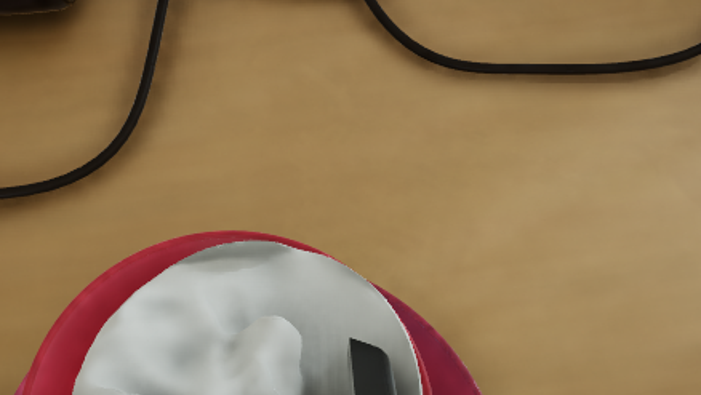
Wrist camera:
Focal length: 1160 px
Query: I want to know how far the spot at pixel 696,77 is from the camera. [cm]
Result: 37.0 cm
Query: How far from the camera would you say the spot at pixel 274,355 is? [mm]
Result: 173 mm
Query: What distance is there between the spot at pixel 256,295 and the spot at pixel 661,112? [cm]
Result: 21.2 cm
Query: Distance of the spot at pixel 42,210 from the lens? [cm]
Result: 33.9 cm
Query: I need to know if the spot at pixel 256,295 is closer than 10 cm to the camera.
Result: No
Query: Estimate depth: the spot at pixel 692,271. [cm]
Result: 34.3 cm
